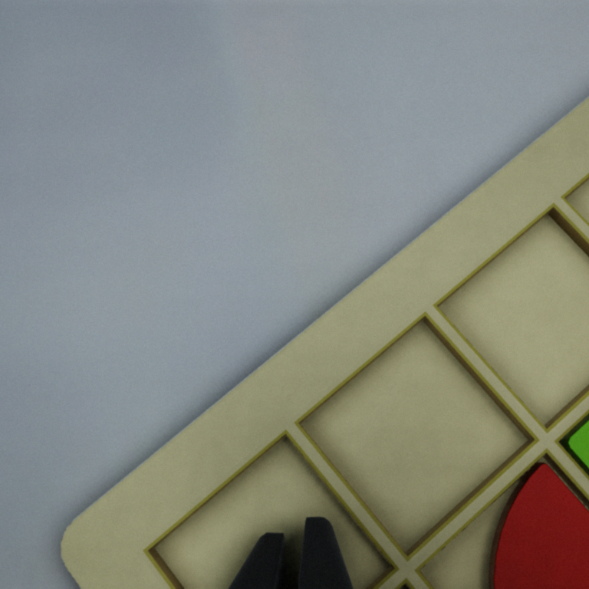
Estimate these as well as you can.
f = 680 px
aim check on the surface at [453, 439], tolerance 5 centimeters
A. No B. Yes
B. Yes
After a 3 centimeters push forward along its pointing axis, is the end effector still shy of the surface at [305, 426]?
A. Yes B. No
B. No
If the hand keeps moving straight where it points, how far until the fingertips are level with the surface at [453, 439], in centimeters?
1.4 centimeters
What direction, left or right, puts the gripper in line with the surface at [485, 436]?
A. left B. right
B. right
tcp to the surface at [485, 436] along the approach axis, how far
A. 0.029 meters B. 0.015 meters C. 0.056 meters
B. 0.015 meters
